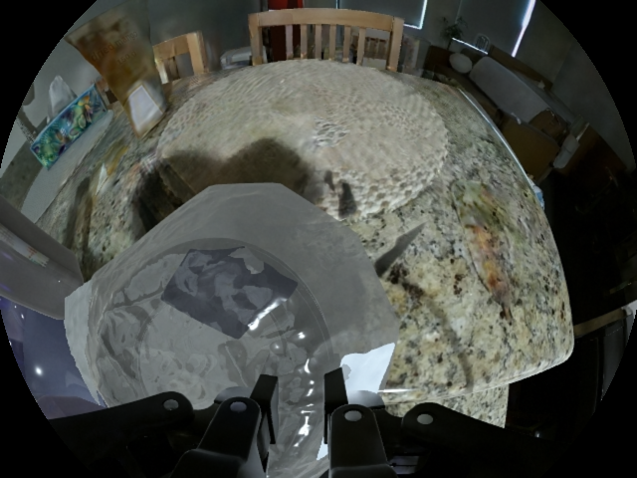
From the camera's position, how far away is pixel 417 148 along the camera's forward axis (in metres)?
0.202

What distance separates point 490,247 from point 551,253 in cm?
10.9

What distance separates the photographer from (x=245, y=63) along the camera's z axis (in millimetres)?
800

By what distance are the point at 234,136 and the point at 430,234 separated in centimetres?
21.0

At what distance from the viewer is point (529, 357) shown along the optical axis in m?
0.108

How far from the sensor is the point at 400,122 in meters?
0.224

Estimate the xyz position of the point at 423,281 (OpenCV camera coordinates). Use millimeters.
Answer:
(73, 30, 143)

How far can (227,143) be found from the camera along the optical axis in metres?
0.204

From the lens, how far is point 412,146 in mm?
203

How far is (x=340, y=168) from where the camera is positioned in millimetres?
184

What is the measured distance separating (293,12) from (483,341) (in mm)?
831

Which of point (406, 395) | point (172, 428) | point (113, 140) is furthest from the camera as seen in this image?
point (113, 140)

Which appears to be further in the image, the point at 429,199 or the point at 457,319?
the point at 429,199

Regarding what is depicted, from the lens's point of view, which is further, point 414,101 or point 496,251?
point 414,101

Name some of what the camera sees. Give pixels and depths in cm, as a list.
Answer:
- wooden chair [171, 48]: 35.5 cm
- brown snack bag [139, 95]: 20.5 cm
- placemat [81, 148]: 24.9 cm

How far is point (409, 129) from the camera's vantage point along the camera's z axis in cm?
21.8

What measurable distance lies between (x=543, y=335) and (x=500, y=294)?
0.237 ft

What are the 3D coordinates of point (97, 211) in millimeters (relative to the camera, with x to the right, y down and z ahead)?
(-266, -33, 175)
